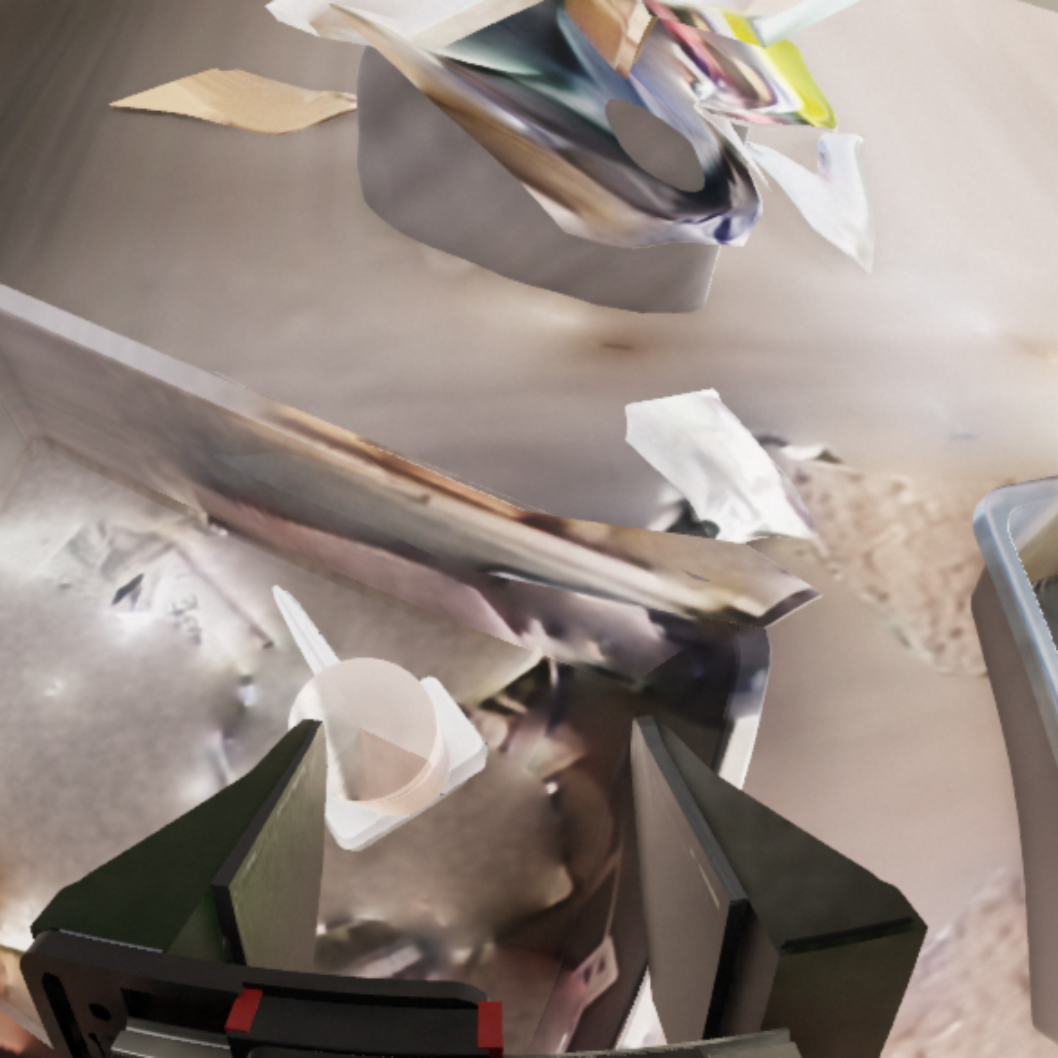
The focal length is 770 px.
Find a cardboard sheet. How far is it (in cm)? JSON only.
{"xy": [196, 98], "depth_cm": 51.6}
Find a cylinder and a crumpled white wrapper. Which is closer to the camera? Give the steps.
Cylinder: at (410, 770), depth ≈ 18.3 cm
Crumpled white wrapper: at (730, 457), depth ≈ 33.0 cm
Depths: 18.3 < 33.0
Answer: cylinder
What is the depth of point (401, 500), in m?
0.259
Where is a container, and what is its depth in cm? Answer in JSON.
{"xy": [620, 136], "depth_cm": 32.6}
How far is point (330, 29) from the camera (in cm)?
31.1
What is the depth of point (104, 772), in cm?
26.5
